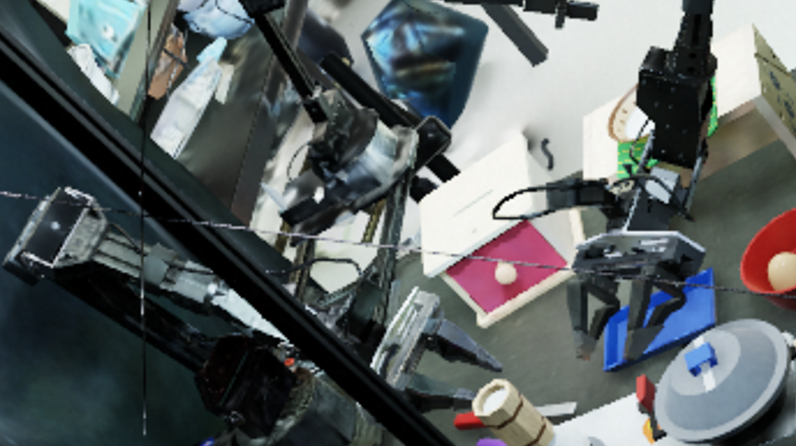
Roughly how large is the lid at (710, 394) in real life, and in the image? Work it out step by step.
Real span ≈ 13.8 cm
Opposite edges: (669, 436), (777, 328)
Apparent span = √((777 - 669)² + (436 - 328)²) = 153 px
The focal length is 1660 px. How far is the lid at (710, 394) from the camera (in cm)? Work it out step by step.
Depth = focal length · real span / apparent span = 1660 · 13.8 / 153 = 149.7 cm
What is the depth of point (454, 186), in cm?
198.9
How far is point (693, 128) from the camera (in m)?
1.573
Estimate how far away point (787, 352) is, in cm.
148.8
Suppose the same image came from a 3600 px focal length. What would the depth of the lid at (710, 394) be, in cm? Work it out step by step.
Depth = focal length · real span / apparent span = 3600 · 13.8 / 153 = 324.7 cm
